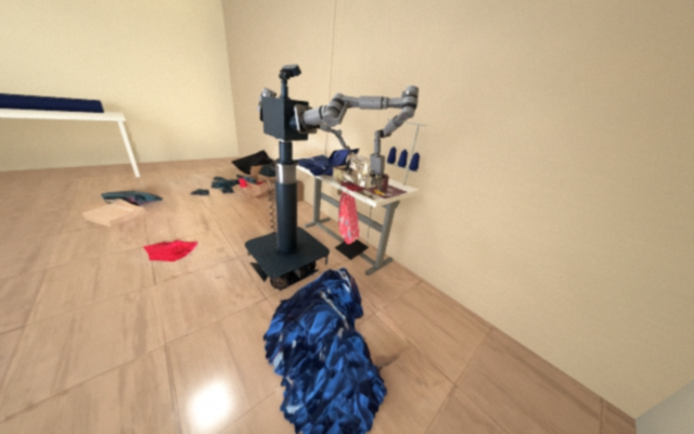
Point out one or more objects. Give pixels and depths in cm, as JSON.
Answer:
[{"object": "red cloth", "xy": [180, 250], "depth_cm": 197.7}, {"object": "navy blue shorts", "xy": [338, 158], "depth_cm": 172.7}, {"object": "cardboard box", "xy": [249, 191], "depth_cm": 310.4}]

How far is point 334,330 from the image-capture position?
1.305 metres

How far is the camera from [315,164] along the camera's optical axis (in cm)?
202.7

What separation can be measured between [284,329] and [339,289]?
1.390 feet

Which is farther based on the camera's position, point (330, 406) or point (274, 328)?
point (274, 328)

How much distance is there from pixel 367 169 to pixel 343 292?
0.891 meters

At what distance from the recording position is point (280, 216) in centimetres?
158.7

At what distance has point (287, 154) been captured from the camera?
1.422 m

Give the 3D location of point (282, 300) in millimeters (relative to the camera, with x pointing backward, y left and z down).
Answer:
(-1628, 476, 612)

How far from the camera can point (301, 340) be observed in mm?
1293

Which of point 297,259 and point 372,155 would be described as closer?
point 372,155

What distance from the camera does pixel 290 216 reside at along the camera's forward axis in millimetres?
1592

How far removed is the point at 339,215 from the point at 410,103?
0.902m

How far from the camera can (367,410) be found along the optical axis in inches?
42.31

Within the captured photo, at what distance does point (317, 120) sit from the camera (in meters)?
1.161

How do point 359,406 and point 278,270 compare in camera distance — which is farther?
point 278,270

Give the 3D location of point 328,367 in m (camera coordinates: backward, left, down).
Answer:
(-1.178, 0.101, 0.801)

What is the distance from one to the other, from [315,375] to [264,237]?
1.123 m
